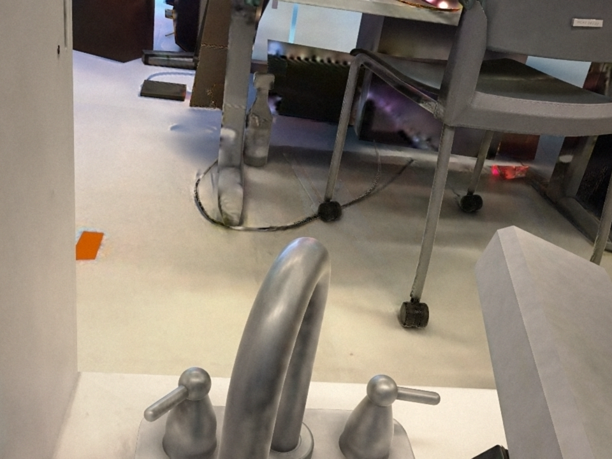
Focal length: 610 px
Give me the range from the camera to the tap spout at (291,279). I need it in inches. Return JSON. -> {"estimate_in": 8.9}
Give me the range from the camera to the bottle at (255,141). I need it in inches. Return JSON. -> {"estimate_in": 71.8}
Give me the range from the camera to the faucet handle at (178,440). I need it in inches. Return JSON. -> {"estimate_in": 12.4}
Give me the range from the camera to the spot at pixel (585,104). I need it in inches. Return JSON. -> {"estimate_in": 47.0}
Give me the range from the camera to the spot at pixel (469,37). I need it in inches. Return JSON. -> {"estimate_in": 42.7}
Give me the range from the camera to the spot at pixel (252,364). I need it in inches. Return JSON. -> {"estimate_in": 8.4}
Looking at this photo, what's the depth of the spot at pixel (18,253), in inches? Return JSON. -> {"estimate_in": 9.1}
What's the distance from my viewpoint to the spot at pixel (5,415), in inches? Return JSON. -> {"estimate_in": 9.1}
